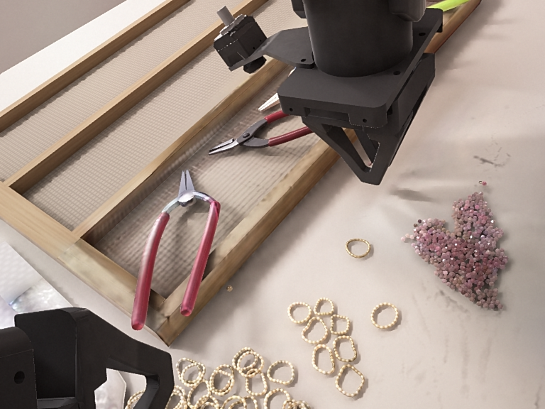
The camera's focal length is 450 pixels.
closer: the red handled pliers located at (273, 141) or the loose gold ring located at (337, 379) ... the loose gold ring
closer: the spot at (526, 150) or the spot at (96, 371) ... the spot at (96, 371)
closer: the spot at (84, 177) or the spot at (62, 116) ... the spot at (84, 177)
closer: the spot at (496, 339) or the spot at (419, 140) ... the spot at (496, 339)
distance between the loose gold ring located at (337, 379) and the spot at (62, 116) ... 44 cm
